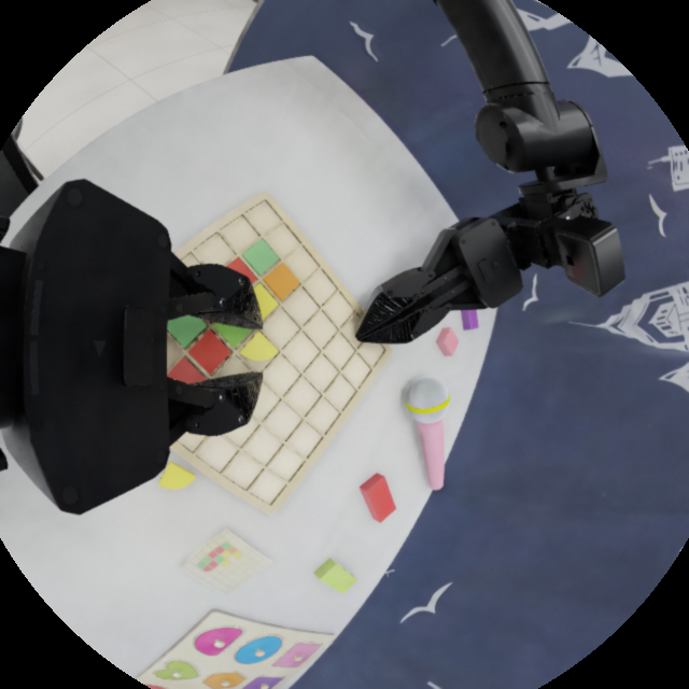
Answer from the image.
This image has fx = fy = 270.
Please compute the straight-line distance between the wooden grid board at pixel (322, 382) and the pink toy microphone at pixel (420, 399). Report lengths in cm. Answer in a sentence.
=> The 3D distance between the wooden grid board at pixel (322, 382) and the pink toy microphone at pixel (420, 399) comes to 11.2 cm.
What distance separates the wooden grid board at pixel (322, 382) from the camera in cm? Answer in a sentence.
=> From the viewpoint of this photo, the wooden grid board at pixel (322, 382) is 25.4 cm away.
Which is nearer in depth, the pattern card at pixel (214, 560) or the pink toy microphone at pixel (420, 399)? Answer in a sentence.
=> Of the pattern card at pixel (214, 560) and the pink toy microphone at pixel (420, 399), the shallower in depth is the pattern card.
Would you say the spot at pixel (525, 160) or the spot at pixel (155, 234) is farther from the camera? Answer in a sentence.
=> Of the spot at pixel (525, 160) and the spot at pixel (155, 234), the more distant from the viewpoint is the spot at pixel (525, 160).
